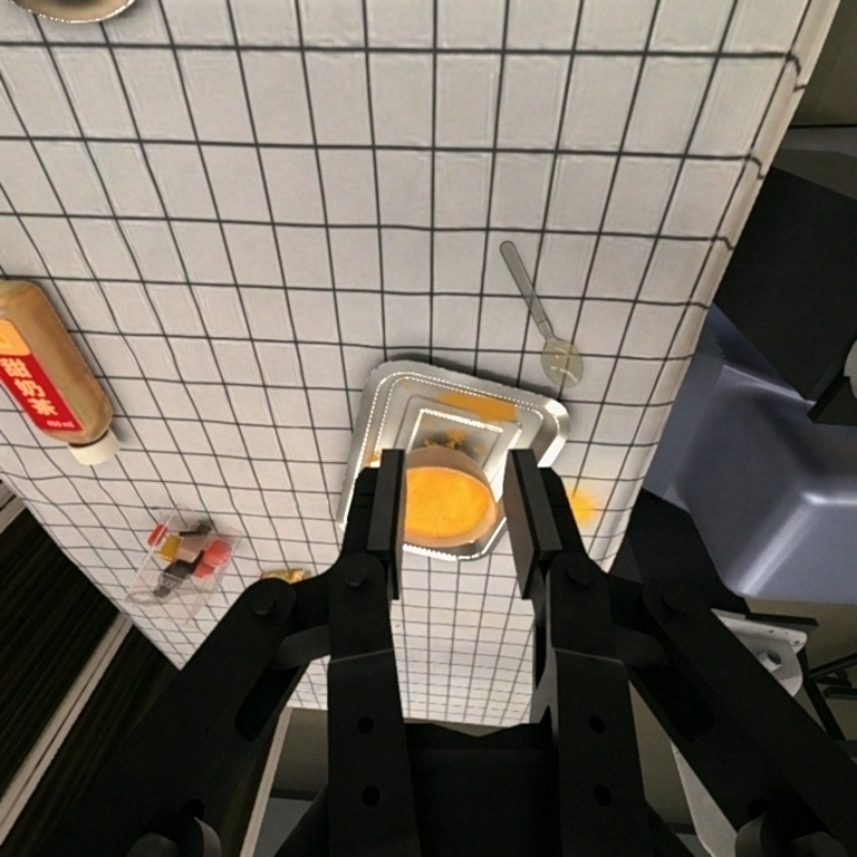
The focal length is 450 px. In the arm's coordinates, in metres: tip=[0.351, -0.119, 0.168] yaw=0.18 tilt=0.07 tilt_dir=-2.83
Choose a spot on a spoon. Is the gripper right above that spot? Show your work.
Spoon: at (568, 364)
Where the gripper would land: (465, 232)
Offset right in the picture: about 0.091 m
Offset up in the picture: about -0.102 m
Picture right, in the arm's axes = (cos(yaw), sin(yaw)) = (cos(0.18), sin(0.18)) = (0.984, 0.179)
Picture up, in the arm's axes = (-sin(yaw), cos(yaw)) = (-0.179, 0.984)
Move = offset right * picture right + offset up * picture up = 0.091 * (0.984, 0.179) + (-0.102) * (-0.179, 0.984) = (0.108, -0.084) m
Goal = tip + move = (0.351, -0.119) + (0.108, -0.084) = (0.459, -0.203) m
Distance to move = sqrt(0.108^2 + (-0.084)^2) = 0.137 m
Lined up (within 0.02 m)? 0.137 >= 0.02, so no
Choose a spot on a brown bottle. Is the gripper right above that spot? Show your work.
Brown bottle: at (32, 348)
Where the gripper would land: (465, 232)
Offset right in the picture: about -0.339 m
Offset up in the picture: about -0.085 m
Picture right, in the arm's axes = (cos(yaw), sin(yaw)) = (cos(0.18), sin(0.18)) = (0.984, 0.179)
Picture up, in the arm's axes = (-sin(yaw), cos(yaw)) = (-0.179, 0.984)
Move = offset right * picture right + offset up * picture up = -0.339 * (0.984, 0.179) + (-0.085) * (-0.179, 0.984) = (-0.318, -0.144) m
Goal = tip + move = (0.351, -0.119) + (-0.318, -0.144) = (0.033, -0.263) m
Distance to move = sqrt((-0.318)^2 + (-0.144)^2) = 0.349 m
Lined up (within 0.02 m)? 0.349 >= 0.02, so no
